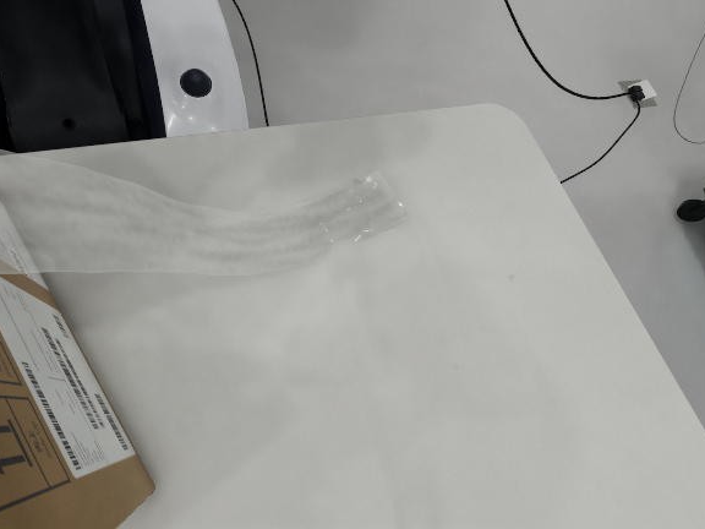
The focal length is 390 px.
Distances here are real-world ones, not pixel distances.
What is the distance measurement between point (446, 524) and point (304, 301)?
16.8cm

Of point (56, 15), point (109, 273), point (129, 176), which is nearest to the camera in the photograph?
point (109, 273)

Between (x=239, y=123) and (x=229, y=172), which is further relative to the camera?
(x=239, y=123)

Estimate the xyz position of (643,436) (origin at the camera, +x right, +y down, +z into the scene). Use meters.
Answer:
(0.216, 0.129, 0.323)

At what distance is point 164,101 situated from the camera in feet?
1.908

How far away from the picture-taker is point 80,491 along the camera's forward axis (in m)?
0.126

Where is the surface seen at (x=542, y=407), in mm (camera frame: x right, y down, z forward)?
(138, 105, 307)

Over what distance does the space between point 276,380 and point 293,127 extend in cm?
21.4

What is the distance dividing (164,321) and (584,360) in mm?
320

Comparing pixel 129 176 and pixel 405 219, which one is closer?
pixel 129 176

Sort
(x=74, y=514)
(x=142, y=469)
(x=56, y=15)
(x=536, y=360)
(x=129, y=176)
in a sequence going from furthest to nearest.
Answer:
(x=56, y=15) → (x=536, y=360) → (x=129, y=176) → (x=142, y=469) → (x=74, y=514)

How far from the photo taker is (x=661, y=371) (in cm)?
35.1

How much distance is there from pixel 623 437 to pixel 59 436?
0.364m

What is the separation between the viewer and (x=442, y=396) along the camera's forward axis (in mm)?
287

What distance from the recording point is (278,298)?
0.279 metres

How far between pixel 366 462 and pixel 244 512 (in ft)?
0.263

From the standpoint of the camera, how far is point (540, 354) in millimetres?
324

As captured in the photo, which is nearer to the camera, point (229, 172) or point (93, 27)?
point (229, 172)

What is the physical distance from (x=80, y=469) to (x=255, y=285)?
15.7cm

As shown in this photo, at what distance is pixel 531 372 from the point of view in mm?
316

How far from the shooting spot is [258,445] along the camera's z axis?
0.239m

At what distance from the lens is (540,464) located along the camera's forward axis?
0.950ft

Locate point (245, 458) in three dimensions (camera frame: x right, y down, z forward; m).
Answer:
(-0.066, 0.118, 0.234)
